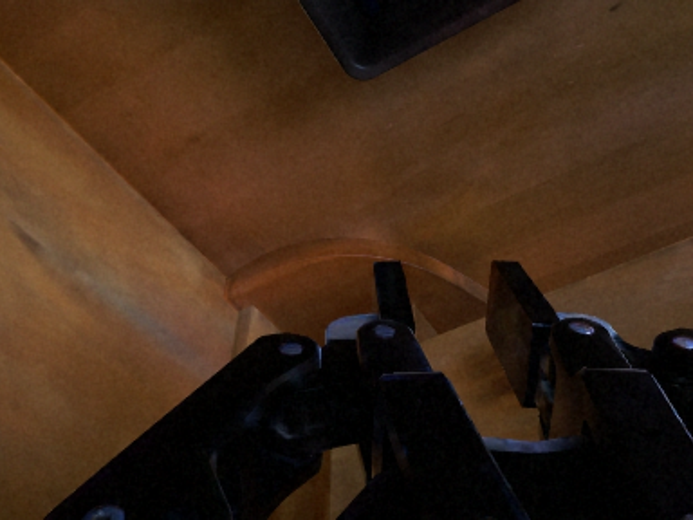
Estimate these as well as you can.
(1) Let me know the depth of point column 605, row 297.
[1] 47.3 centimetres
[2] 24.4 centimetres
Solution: 2
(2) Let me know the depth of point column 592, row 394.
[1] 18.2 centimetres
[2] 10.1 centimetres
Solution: 2
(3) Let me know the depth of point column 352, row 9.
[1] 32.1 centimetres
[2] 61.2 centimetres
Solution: 1
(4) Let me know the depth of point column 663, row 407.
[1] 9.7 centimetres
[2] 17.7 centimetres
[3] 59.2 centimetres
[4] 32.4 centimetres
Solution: 1
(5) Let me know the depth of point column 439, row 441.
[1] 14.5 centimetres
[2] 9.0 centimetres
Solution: 2
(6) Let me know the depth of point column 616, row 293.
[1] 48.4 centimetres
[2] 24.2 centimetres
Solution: 2
